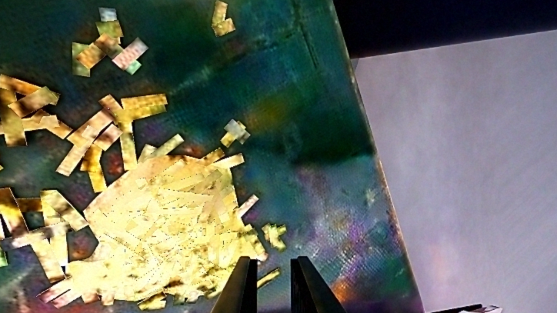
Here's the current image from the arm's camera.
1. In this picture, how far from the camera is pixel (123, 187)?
10.8 cm
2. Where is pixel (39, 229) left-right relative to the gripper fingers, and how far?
Left 10.3 cm
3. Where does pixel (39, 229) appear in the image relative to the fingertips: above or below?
Above
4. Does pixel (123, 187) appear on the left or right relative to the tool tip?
Left
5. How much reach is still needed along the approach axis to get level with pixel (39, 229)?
0.6 cm
